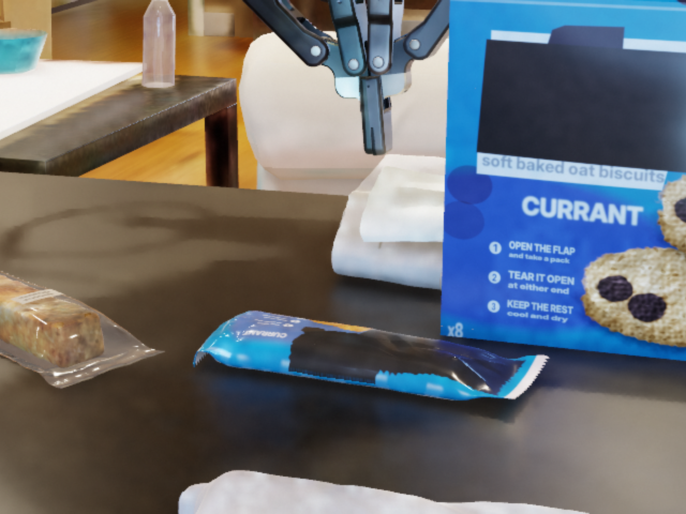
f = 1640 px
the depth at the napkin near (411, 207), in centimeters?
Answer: 76.3 cm.
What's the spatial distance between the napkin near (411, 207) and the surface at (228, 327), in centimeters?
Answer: 13.4 cm.
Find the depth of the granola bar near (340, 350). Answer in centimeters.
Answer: 64.4 cm.
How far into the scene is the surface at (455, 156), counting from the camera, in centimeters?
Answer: 68.3 cm.
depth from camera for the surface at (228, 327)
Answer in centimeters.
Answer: 66.7 cm.
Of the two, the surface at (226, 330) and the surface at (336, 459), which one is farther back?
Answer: The surface at (226, 330).
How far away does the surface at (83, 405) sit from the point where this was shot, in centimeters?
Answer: 62.5 cm.
